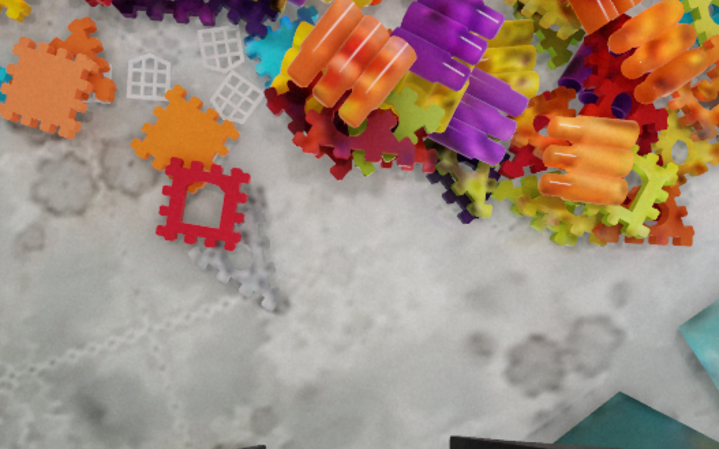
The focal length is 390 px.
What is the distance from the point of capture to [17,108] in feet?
0.679

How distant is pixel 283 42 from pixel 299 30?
0.105 ft

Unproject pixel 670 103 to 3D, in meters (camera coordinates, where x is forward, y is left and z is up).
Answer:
(0.246, -0.183, 0.072)

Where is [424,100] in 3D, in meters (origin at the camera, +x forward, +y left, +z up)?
(0.202, -0.033, 0.063)

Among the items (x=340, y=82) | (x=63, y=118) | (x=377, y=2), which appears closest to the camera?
(x=340, y=82)

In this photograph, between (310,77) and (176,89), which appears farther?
(176,89)

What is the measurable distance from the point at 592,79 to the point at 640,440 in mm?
195

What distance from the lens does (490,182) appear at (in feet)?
0.765

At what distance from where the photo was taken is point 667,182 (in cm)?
23.2

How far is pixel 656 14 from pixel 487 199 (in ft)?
0.409

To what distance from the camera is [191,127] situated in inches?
8.62

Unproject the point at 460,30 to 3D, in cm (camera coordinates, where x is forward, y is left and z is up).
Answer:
(18.6, -4.6, 8.9)

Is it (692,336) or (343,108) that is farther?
(692,336)

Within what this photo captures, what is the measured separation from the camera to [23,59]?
8.18 inches

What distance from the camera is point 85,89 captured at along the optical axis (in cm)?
20.8

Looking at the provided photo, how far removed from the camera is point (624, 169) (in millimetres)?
215

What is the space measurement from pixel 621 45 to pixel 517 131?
0.063 metres

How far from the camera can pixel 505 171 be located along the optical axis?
0.765 ft

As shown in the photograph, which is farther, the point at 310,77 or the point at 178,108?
the point at 178,108

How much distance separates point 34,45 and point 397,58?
20.4 cm

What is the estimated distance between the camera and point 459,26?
0.613 ft

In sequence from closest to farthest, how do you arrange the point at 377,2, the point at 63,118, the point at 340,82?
the point at 340,82
the point at 63,118
the point at 377,2

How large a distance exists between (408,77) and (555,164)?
0.092 metres
